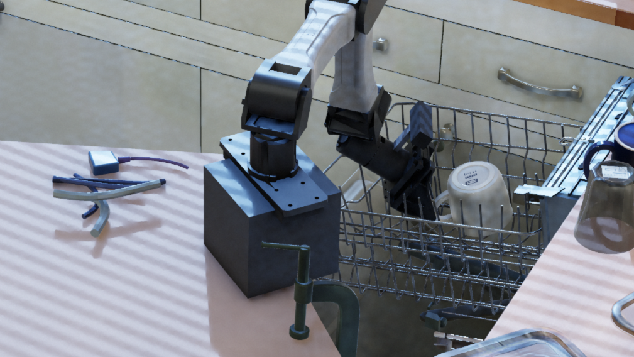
> Say the depth of the surface at x=209, y=266. No need to be exact. Tell me briefly.
The surface at x=209, y=266 sits about 2.7 meters away.
> The surface at x=535, y=202 vs the surface at x=212, y=334: how much deeper into the scene is the first? No need to be exact. Tell me briefly.
Something like 0.6 meters.
> camera to the dishwasher rack @ x=452, y=259 distance pls
No need to be exact. Tell me briefly.
The dishwasher rack @ x=452, y=259 sits about 3.1 meters away.
> How far into the scene is the surface at x=514, y=242, counting from the camera? No need to be exact. Tell me briefly.
3.4 meters from the camera.
> Find the distance between the dishwasher rack @ x=452, y=259 and the surface at x=212, y=334. No need to be exact. Tell me briefly.
My estimate is 0.6 meters.
> What depth does the camera see the surface at x=280, y=292 at? No need to be exact. Tell me briefly.
Close to 2.7 meters.
